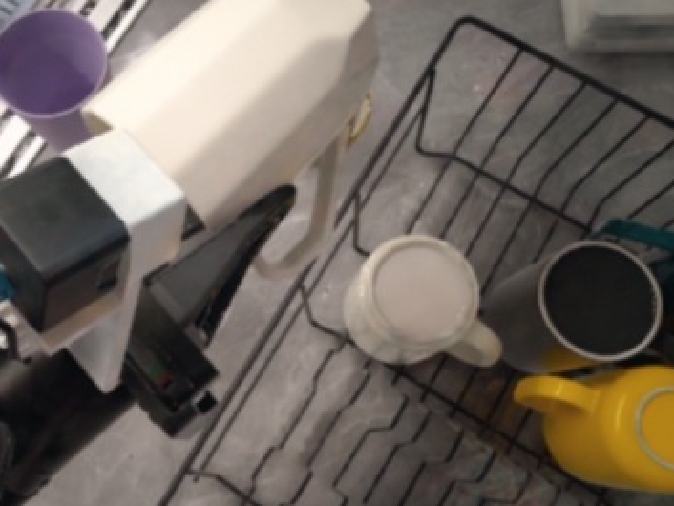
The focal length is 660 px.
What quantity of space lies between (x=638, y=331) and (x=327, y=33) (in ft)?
1.036

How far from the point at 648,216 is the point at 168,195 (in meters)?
0.556

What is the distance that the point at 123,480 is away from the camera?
0.510 meters

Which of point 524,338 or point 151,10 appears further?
point 151,10

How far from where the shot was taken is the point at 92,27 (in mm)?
467

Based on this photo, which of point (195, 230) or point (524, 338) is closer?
point (195, 230)

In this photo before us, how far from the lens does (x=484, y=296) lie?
0.589 m

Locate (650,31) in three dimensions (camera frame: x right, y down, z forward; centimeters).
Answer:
(27.4, -19.6, 64.9)

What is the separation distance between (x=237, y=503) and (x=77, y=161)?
424 millimetres

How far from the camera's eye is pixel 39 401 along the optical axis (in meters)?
0.215

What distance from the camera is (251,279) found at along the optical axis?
1.857 feet

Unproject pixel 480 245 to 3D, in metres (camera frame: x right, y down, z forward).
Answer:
(0.121, -0.006, 0.600)

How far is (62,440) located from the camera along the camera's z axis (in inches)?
8.76

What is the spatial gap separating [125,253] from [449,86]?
519 mm

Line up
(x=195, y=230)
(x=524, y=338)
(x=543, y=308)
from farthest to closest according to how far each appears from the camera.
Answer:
1. (x=524, y=338)
2. (x=543, y=308)
3. (x=195, y=230)

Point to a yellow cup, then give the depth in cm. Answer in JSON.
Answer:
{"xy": [632, 436], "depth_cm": 44.5}

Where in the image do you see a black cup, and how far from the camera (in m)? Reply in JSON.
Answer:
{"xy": [566, 329], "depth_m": 0.457}

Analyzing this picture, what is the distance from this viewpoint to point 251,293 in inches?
22.17

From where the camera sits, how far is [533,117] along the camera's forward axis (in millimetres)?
637
